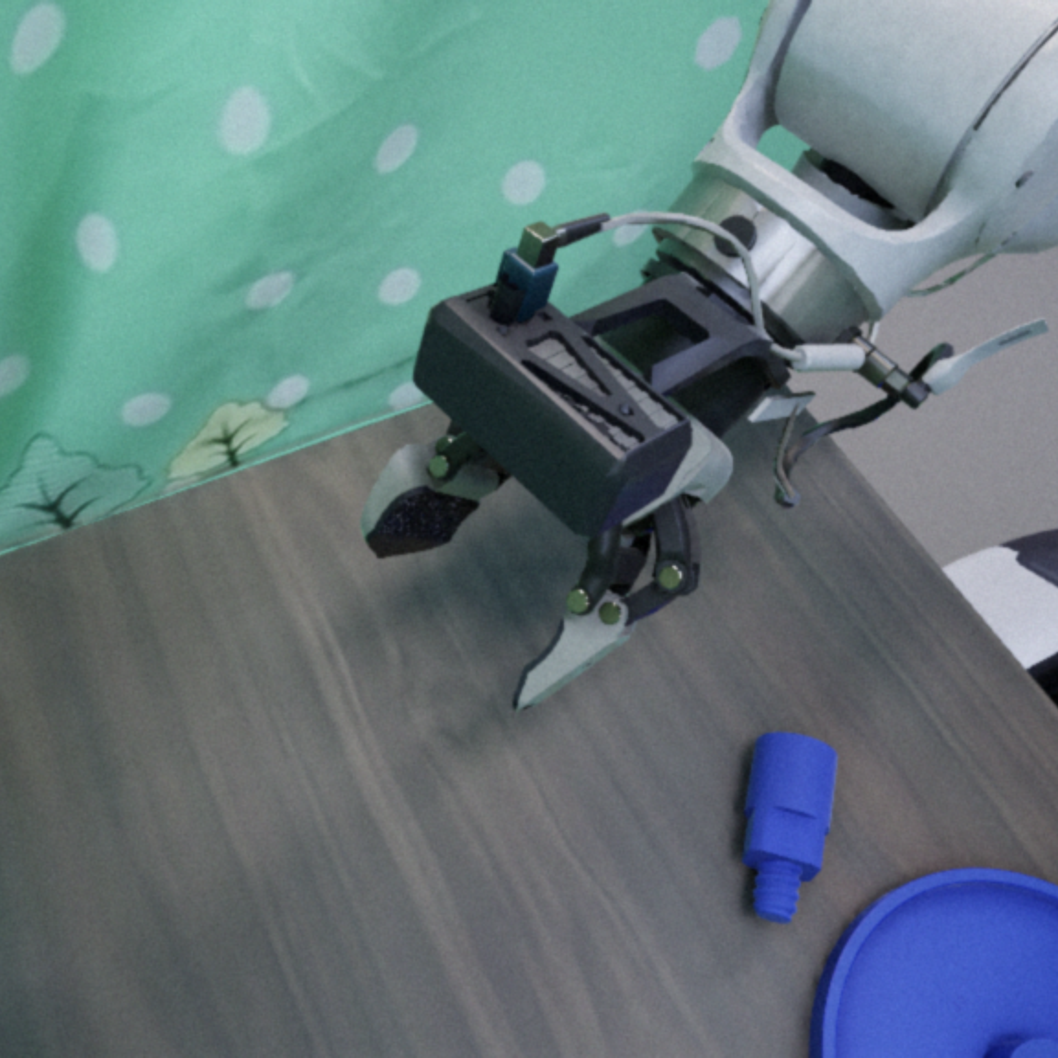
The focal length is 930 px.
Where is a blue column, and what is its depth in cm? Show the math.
Position in the image: (783, 765)
Edge pixels: (774, 921), (797, 735)
Span in the image = √((797 - 774)² + (921 - 735)²) = 187 px
Physical span ≈ 9.3 cm
Distance = focal length × physical span / span in the image = 930 × 9.3 / 187 = 46.3 cm
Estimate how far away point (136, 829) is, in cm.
48.6
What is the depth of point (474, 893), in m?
0.480
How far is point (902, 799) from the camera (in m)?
0.519
